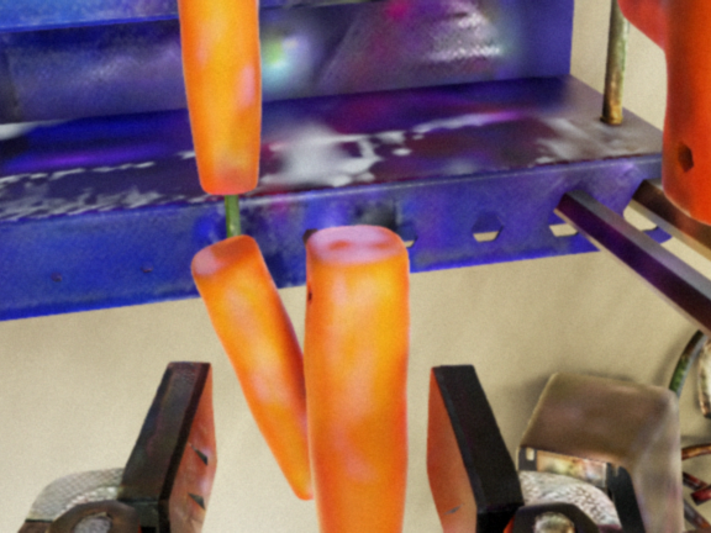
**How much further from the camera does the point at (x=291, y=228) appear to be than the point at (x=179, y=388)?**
8.2 centimetres behind.

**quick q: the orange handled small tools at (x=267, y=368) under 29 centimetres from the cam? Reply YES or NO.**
YES

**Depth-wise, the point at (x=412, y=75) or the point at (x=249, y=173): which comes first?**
Pretty sure it's the point at (x=249, y=173).

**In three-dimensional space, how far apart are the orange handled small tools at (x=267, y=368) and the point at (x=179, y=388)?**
My estimate is 3.3 centimetres.

